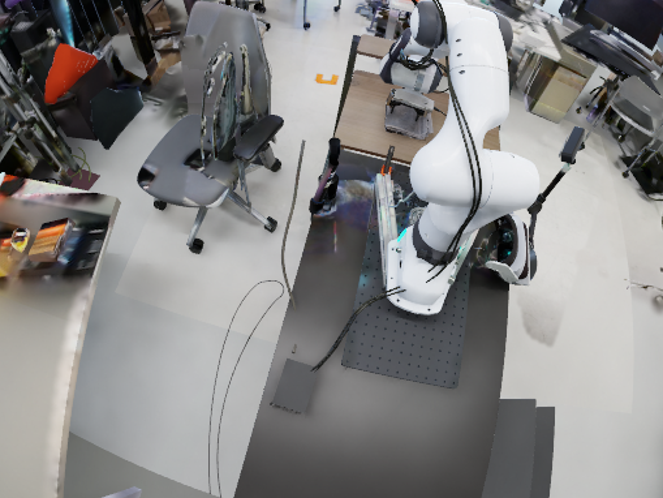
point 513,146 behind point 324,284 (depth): 137.8 cm
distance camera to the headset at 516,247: 90.1 cm
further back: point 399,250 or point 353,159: point 353,159
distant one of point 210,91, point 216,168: point 216,168
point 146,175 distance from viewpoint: 144.9 cm
